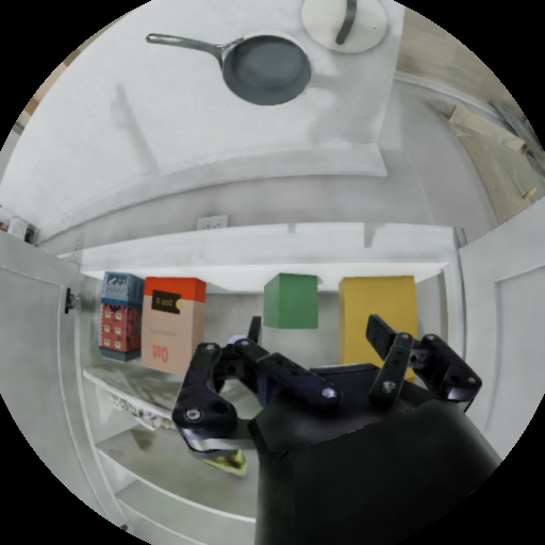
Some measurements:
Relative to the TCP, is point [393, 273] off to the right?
Yep
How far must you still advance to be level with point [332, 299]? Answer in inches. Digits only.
13.0
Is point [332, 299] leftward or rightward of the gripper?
right
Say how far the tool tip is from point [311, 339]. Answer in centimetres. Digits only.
36.1
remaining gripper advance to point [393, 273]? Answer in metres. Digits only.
0.122
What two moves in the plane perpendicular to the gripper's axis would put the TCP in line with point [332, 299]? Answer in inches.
right 4.5; down 4.2
